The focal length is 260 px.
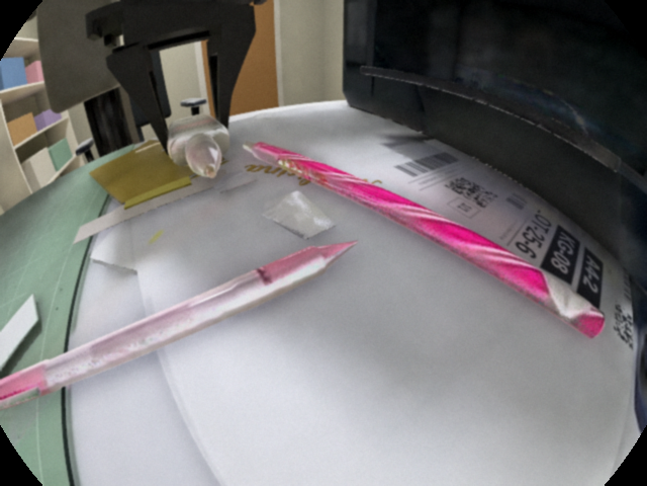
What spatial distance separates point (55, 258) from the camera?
7.2cm

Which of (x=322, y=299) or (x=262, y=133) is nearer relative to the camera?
(x=322, y=299)

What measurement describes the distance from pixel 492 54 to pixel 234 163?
0.894 ft

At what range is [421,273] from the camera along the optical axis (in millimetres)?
70

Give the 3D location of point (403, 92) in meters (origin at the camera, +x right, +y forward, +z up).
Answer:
(0.064, 0.172, 0.119)

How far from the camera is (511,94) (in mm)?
177

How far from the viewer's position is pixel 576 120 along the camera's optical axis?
12.5 cm

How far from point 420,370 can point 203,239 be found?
0.076 meters

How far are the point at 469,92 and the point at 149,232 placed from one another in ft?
0.459

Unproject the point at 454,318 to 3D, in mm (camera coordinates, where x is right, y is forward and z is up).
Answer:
(34, 58, -19)

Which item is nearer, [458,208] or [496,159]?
[458,208]

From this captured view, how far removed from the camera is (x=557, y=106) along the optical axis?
13.7 cm

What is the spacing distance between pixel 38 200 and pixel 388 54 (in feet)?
1.143

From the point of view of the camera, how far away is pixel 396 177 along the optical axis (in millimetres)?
115

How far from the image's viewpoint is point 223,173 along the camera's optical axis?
4.63 inches

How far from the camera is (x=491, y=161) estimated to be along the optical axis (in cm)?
13.2

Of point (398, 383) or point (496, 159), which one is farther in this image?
point (496, 159)
